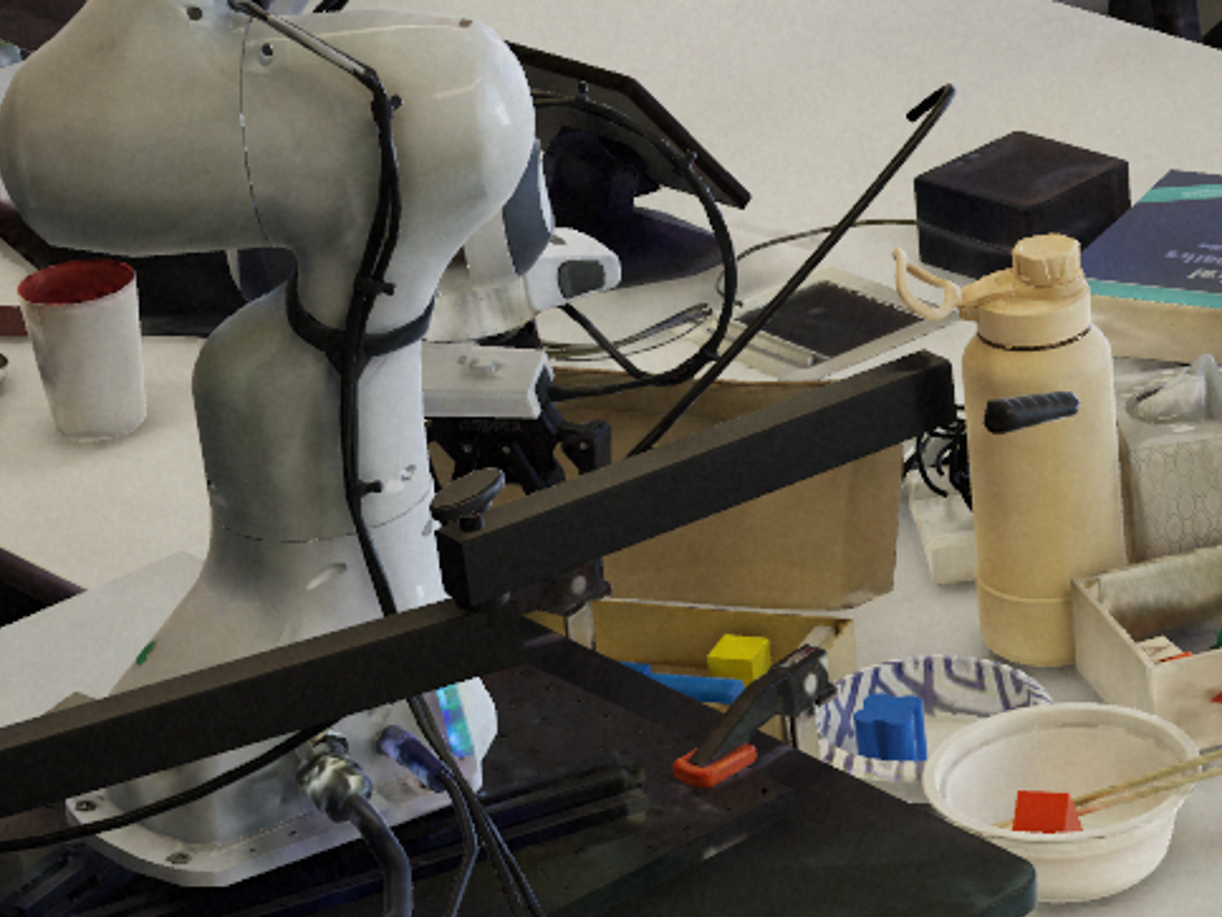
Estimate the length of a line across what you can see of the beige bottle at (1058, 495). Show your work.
True span ≈ 9.0 cm
Endpoints: (972, 501), (1120, 492)
Apparent span = sqrt((1120 - 972)^2 + (501 - 492)^2) = 148 px
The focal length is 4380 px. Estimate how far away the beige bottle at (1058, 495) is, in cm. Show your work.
Distance = focal length * true span / apparent span = 4380 * 9.0 / 148 = 266.4 cm
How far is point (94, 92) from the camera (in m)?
2.056
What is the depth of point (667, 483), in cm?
160.8
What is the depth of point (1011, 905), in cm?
215.5
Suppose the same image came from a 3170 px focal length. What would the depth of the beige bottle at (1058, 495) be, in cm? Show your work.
Distance = focal length * true span / apparent span = 3170 * 9.0 / 148 = 192.8 cm
